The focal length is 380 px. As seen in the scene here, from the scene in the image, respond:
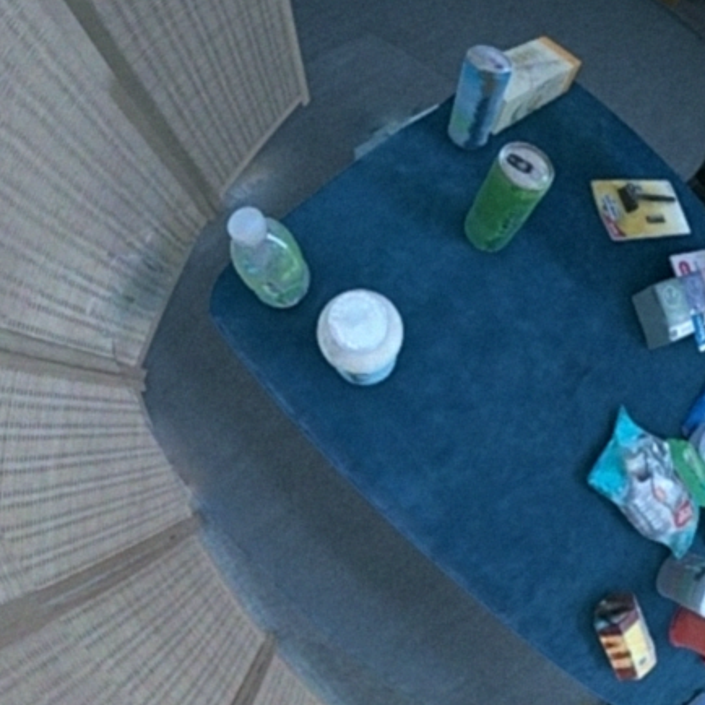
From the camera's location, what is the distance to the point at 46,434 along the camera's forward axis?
2.125ft

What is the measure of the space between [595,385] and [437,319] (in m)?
0.21

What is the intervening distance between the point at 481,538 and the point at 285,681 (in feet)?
3.50

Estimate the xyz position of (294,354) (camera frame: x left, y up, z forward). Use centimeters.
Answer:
(6.4, -0.3, 41.9)

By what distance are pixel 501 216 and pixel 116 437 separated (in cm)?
106.8

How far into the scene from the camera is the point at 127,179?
0.79 metres

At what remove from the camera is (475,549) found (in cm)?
37.6

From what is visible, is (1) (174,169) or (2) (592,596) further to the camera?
(1) (174,169)

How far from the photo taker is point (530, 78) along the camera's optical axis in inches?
15.23

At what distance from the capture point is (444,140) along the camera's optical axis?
452mm

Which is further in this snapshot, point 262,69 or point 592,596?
point 262,69

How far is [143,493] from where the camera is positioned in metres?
0.92

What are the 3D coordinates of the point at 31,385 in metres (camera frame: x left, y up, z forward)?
(0.739, -0.094, 0.657)

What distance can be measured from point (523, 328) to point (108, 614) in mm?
917

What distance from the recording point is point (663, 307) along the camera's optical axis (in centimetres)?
35.3

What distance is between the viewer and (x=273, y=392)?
16.30 inches

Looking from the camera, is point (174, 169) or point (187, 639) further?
point (174, 169)
